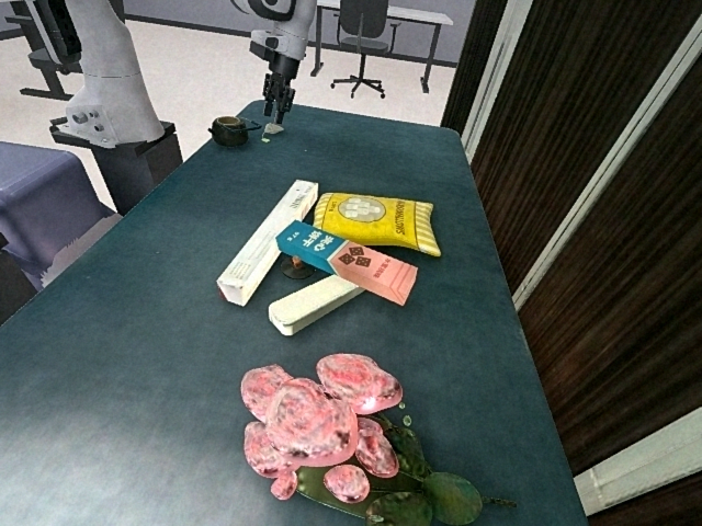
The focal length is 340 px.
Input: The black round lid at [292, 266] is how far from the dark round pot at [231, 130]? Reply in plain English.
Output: They're about 455 mm apart.
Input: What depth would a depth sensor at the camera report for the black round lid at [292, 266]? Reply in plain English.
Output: Close to 554 mm.
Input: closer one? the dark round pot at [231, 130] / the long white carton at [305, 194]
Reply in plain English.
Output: the long white carton
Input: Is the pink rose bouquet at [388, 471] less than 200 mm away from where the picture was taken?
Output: No
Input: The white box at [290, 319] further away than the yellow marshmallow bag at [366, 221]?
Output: No
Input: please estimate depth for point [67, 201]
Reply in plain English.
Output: Maybe 708 mm.
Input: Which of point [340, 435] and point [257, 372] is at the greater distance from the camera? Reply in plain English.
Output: It would be point [257, 372].
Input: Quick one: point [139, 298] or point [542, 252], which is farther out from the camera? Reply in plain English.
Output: It's point [542, 252].
